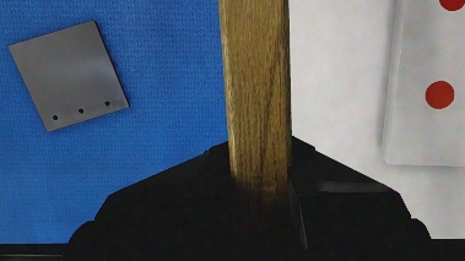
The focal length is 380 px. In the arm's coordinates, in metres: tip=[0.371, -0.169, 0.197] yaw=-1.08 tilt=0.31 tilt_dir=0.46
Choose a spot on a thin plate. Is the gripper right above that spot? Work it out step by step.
Thin plate: pixel (60, 90)
Where the gripper would land: (264, 89)
Gap right in the picture ~ -0.142 m
Gap up in the picture ~ 0.000 m
Picture right, in the arm's axes = (cos(yaw), sin(yaw)) = (cos(-1.08), sin(-1.08)) = (0.471, -0.882)
Picture up, in the arm's axes = (-sin(yaw), cos(yaw)) = (0.882, 0.471)
Move = gap right * picture right + gap up * picture up = -0.142 * (0.471, -0.882) + 0.000 * (0.882, 0.471) = (-0.067, 0.125) m
Target = tip + move = (0.371, -0.169) + (-0.067, 0.125) = (0.304, -0.044) m
Distance to move = sqrt((-0.067)**2 + 0.125**2) = 0.142 m
Lined up (within 0.02 m)? 0.142 >= 0.02, so no
